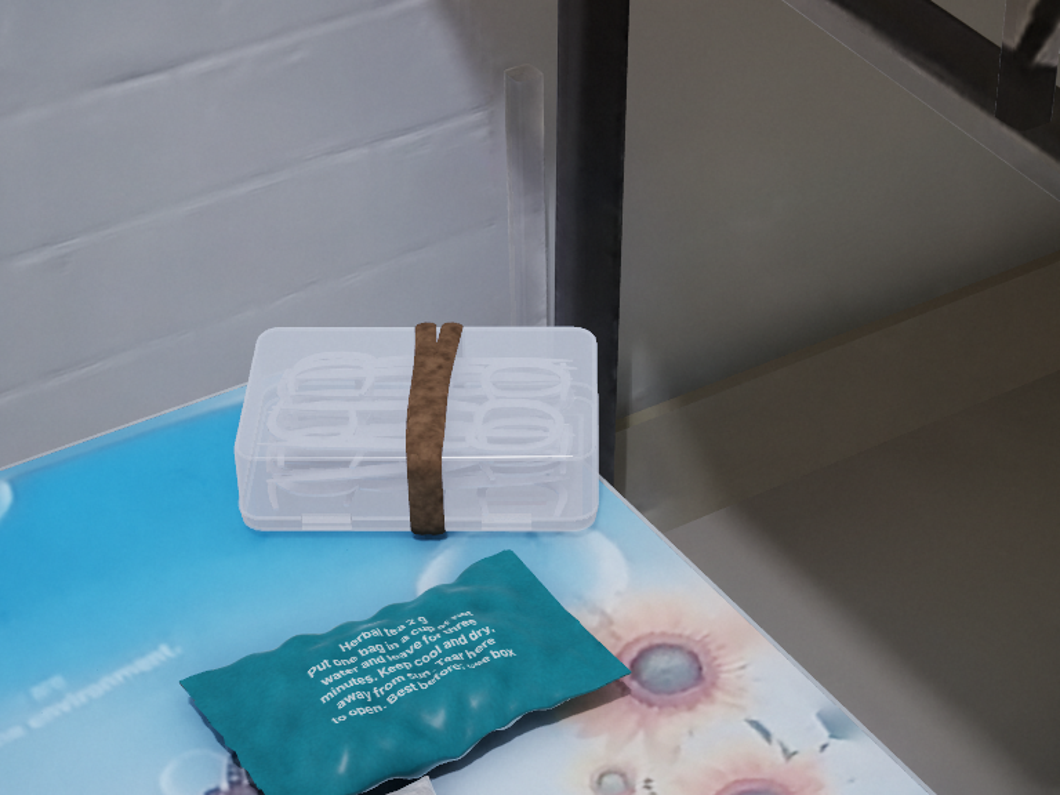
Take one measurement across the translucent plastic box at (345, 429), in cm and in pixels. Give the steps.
Actual size ≈ 3.9 cm
Edges: (239, 429), (405, 429)
Size in pixels = 405 - 239 = 166 px
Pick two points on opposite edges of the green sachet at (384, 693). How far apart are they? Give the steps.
Actual size ≈ 8.2 cm
Edges: (237, 753), (575, 617)
Size in pixels = sqrt((575 - 237)^2 + (753 - 617)^2) = 364 px
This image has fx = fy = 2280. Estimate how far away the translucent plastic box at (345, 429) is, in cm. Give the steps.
Depth = focal length * actual size / size in pixels = 2280 * 3.9 / 166 = 53.6 cm
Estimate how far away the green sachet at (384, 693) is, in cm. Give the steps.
Depth = focal length * actual size / size in pixels = 2280 * 8.2 / 364 = 51.4 cm
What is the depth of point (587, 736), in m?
0.49
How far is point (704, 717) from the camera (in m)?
0.49
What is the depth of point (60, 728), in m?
0.49
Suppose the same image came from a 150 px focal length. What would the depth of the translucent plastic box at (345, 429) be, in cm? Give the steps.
Depth = focal length * actual size / size in pixels = 150 * 3.9 / 166 = 3.5 cm
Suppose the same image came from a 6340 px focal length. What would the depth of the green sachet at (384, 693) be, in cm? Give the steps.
Depth = focal length * actual size / size in pixels = 6340 * 8.2 / 364 = 142.8 cm
